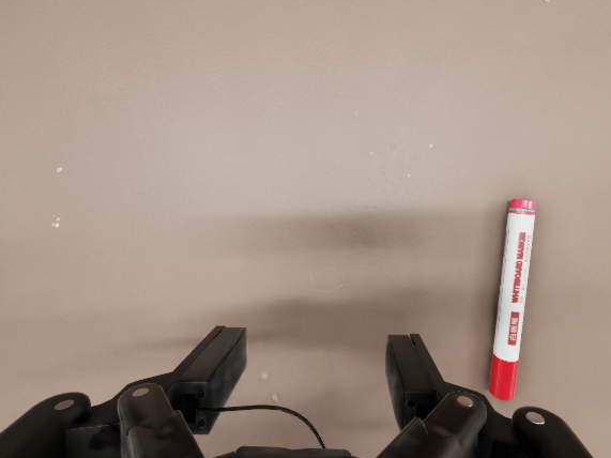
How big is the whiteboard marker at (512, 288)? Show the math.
Physical size ≈ 11.3 cm
Edge pixels: (504, 360), (523, 200)
Size in pixels = √((523 - 504)² + (360 - 200)²) = 161 px
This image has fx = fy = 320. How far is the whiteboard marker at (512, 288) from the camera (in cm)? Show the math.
Depth = focal length · physical size / size in pixels = 320 · 11.3 / 161 = 22.5 cm
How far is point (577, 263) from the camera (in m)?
0.240
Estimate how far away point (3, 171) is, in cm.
23.6
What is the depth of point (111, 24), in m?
0.229
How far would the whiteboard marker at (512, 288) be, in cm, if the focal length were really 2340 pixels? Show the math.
Depth = focal length · physical size / size in pixels = 2340 · 11.3 / 161 = 164.2 cm
